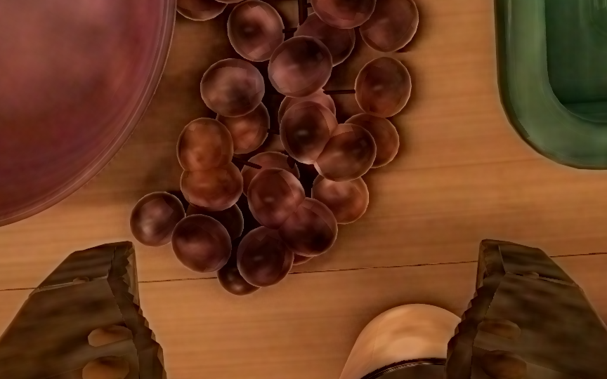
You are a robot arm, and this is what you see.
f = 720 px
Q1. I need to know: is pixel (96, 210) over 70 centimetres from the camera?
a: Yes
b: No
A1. b

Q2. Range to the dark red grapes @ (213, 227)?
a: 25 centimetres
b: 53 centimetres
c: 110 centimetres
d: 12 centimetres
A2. a

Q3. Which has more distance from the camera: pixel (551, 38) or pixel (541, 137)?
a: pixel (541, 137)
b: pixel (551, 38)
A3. b

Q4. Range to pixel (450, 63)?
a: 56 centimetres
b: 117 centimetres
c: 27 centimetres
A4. c

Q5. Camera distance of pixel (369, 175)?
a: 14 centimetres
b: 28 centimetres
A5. b

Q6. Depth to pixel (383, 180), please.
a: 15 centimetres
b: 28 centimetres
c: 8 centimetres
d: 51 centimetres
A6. b

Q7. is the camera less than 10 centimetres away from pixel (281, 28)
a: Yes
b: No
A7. b

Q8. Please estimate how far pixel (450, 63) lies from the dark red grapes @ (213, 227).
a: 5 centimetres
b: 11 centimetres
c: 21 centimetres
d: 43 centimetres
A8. b

